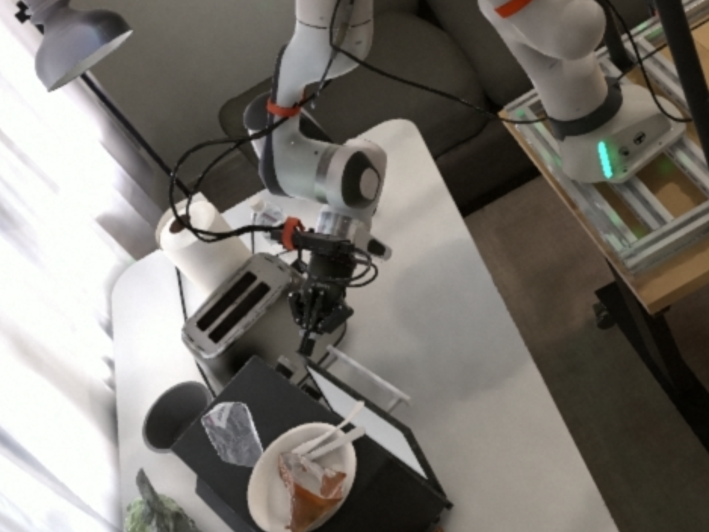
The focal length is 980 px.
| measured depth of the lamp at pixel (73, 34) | 1.73 meters. |
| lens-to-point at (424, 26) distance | 2.94 meters. |
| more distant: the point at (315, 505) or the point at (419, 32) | The point at (419, 32). |
